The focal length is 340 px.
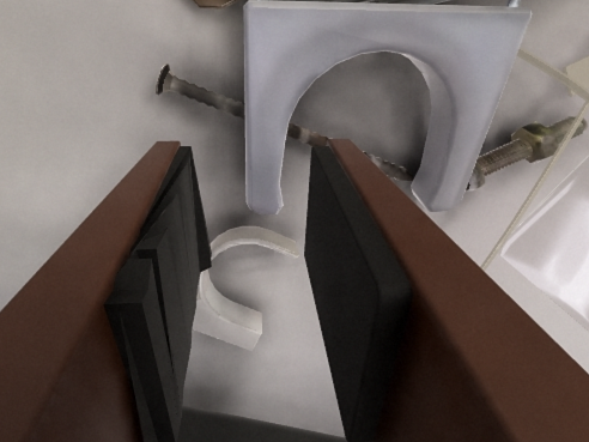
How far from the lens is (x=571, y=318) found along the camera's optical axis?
12.8 cm

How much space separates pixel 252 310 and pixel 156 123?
0.06m

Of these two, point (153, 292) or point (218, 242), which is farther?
point (218, 242)

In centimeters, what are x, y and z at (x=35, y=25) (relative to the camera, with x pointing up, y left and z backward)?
(5.0, 6.6, -7.4)

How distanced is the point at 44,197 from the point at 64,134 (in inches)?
0.77

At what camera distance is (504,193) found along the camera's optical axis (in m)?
0.11

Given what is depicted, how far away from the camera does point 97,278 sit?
0.03 m

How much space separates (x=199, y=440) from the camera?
109 millimetres

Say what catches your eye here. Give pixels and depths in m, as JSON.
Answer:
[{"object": "cream zip tie", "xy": [564, 140], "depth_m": 0.090}]

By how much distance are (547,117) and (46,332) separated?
0.12 m

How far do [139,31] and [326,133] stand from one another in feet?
0.18

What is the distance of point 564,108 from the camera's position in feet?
0.33

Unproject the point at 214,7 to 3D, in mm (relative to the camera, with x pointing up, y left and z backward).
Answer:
(53, 20, -76)

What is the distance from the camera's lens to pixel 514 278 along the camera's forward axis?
0.12 metres

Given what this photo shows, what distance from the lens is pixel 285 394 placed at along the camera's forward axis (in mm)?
126

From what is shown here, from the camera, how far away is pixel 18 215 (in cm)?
9.1

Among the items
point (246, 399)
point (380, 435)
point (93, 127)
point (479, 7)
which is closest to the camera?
point (380, 435)

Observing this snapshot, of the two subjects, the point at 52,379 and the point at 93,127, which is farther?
the point at 93,127
